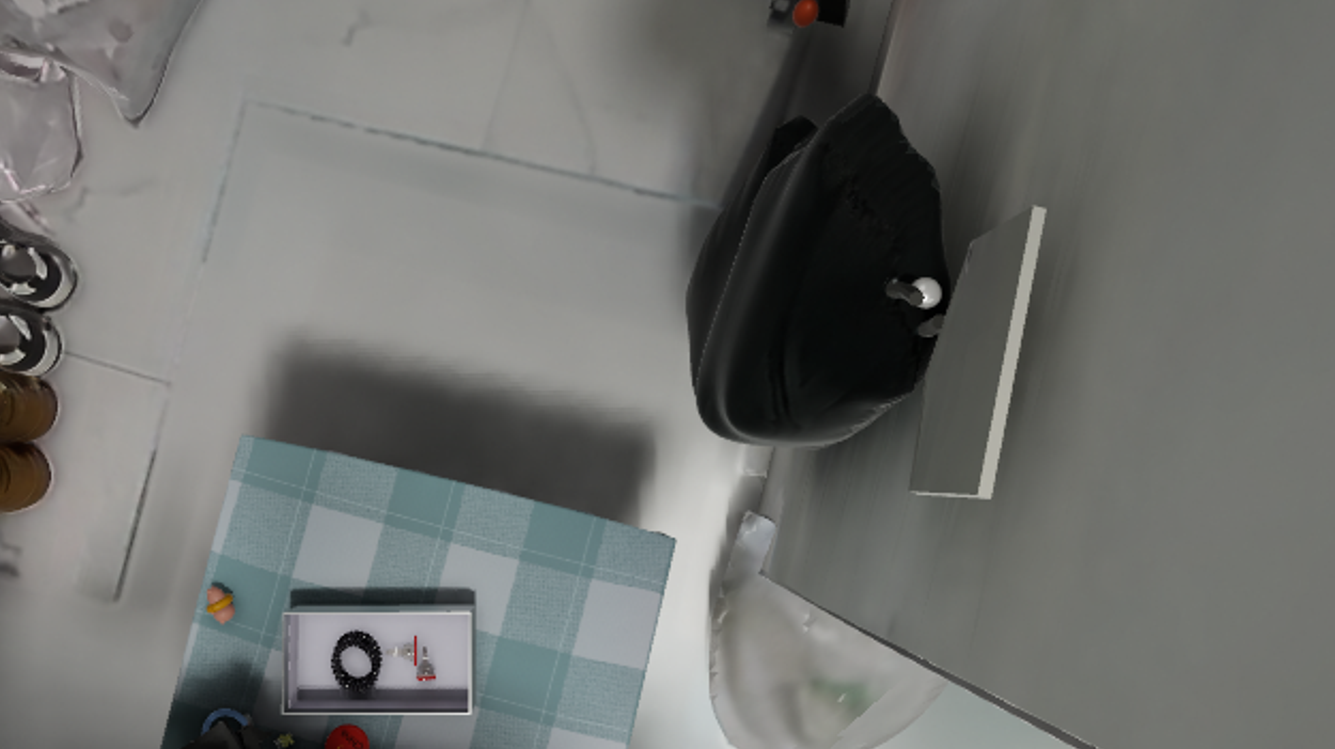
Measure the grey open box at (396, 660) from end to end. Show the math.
Real size ~ 19.3 cm
Opposite edges: (282, 660), (475, 660)
Size in the image = 475 - 282 = 193 px
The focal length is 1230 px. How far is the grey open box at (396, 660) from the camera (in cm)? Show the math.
Depth = focal length * real size / size in the image = 1230 * 19.3 / 193 = 123.0 cm
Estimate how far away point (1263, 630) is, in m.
0.460
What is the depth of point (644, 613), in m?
1.265
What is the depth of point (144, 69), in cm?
171.8
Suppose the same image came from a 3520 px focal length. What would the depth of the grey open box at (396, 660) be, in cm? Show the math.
Depth = focal length * real size / size in the image = 3520 * 19.3 / 193 = 352.0 cm
